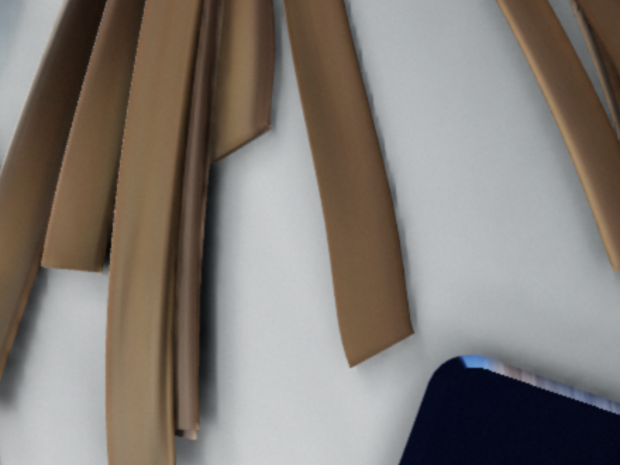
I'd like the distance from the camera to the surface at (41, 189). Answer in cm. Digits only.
14.0
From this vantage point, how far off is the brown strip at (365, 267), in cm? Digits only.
13.1
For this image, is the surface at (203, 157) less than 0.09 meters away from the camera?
nope
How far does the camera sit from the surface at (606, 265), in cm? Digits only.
13.1
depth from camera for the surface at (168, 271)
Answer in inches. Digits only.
5.0
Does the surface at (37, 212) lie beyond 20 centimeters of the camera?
nope
